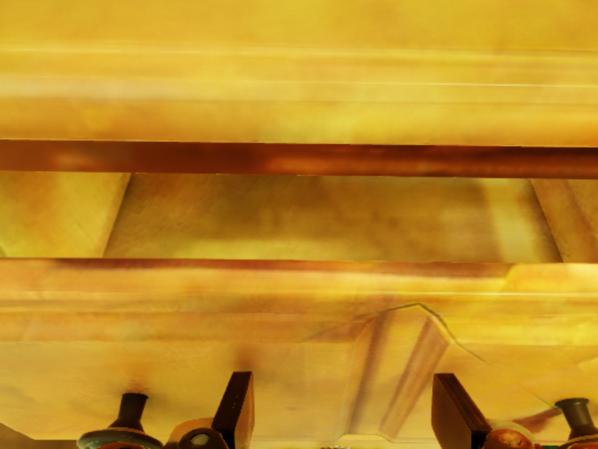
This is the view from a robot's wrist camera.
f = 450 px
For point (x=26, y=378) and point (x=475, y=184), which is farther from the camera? point (x=475, y=184)
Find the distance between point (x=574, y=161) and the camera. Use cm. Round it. 16
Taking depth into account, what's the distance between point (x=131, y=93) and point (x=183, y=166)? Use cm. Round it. 5
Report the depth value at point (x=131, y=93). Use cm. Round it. 12
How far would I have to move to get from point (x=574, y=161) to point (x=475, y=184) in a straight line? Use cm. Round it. 18
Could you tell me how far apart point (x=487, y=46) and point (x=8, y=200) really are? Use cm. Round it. 21
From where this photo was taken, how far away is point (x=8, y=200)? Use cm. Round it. 21
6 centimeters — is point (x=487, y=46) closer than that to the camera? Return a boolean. false
